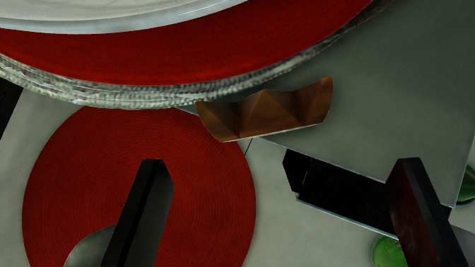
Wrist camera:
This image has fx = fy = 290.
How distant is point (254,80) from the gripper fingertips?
roughly 6.4 cm
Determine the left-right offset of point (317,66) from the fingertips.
2.5 cm to the right
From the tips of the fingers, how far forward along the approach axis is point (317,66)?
roughly 7.2 cm
